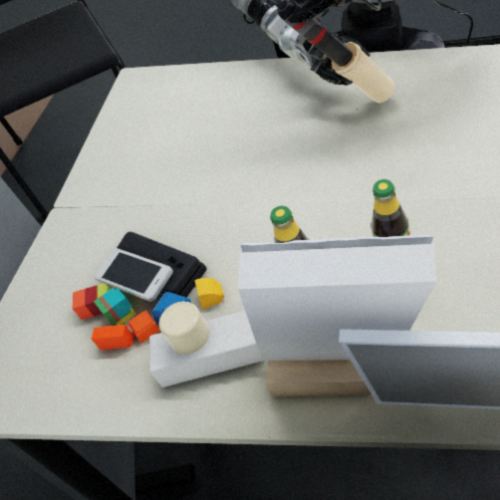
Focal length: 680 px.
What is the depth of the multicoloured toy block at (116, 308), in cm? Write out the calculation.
True span ≈ 4.5 cm
Endpoints: (104, 293), (123, 317)
Apparent span = √((123 − 104)² + (317 − 293)²) = 31 px
Distance from the camera = focal length × true span ÷ apparent span = 680 × 4.5 ÷ 31 = 98.7 cm
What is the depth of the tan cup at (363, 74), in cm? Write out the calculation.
True span ≈ 5.1 cm
Endpoints: (355, 86), (373, 62)
Apparent span = √((373 − 355)² + (86 − 62)²) = 30 px
Distance from the camera = focal length × true span ÷ apparent span = 680 × 5.1 ÷ 30 = 115.6 cm
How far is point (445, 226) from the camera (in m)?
1.033
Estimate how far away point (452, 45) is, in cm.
238.7
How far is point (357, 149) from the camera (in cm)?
117.7
